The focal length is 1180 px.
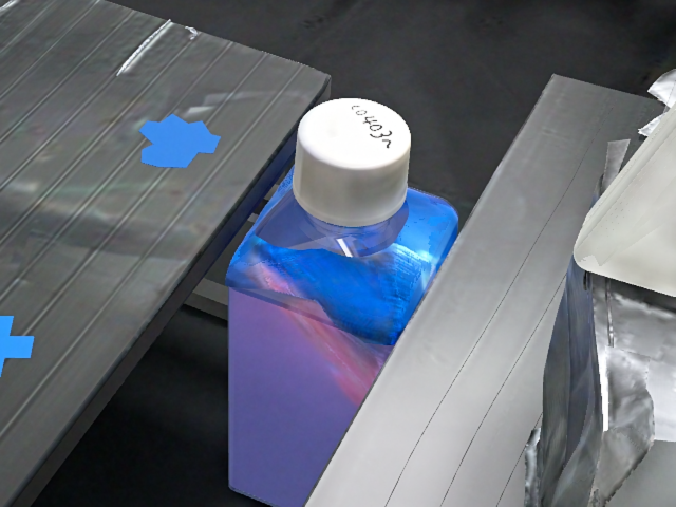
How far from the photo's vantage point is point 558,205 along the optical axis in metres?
0.43

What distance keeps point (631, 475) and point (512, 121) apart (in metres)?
0.51

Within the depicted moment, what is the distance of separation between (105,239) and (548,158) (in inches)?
6.67

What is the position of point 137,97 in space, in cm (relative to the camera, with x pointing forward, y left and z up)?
(45.6, 7.7, 6.0)

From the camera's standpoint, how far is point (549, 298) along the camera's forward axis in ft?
1.30

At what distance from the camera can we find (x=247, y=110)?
45.4 cm

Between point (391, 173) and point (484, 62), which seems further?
point (484, 62)

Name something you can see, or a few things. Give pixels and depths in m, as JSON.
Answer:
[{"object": "white bottle cap", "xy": [364, 137], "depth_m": 0.397}]

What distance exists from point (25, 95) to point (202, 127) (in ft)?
0.23

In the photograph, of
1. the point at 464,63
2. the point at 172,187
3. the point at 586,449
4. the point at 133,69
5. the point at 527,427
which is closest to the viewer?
the point at 586,449

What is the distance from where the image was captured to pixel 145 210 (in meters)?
0.41

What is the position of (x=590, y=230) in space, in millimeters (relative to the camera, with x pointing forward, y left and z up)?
(240, -51, 5)

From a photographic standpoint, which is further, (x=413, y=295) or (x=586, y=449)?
(x=413, y=295)

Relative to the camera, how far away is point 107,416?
53.9 centimetres

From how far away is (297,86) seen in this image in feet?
1.53

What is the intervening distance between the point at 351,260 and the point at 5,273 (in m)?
0.12

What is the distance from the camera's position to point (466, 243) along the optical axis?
1.358 feet

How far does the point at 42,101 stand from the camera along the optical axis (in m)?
0.45
